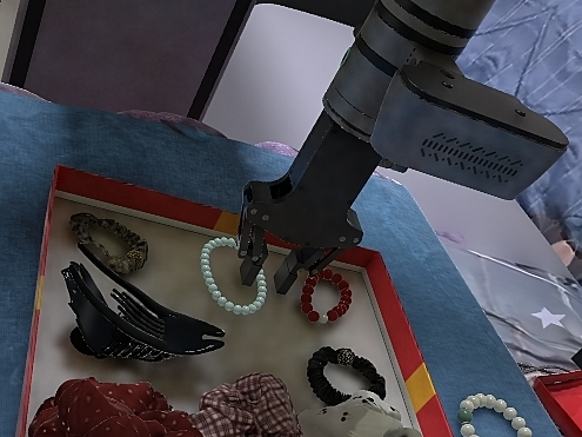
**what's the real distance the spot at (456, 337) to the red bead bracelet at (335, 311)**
133 mm

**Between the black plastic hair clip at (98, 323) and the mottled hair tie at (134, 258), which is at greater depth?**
the mottled hair tie

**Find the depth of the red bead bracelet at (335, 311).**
542 mm

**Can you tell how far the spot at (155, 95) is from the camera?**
789 mm

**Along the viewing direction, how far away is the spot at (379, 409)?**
424 mm

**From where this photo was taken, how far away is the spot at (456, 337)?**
618 mm

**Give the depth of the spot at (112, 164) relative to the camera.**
579 mm

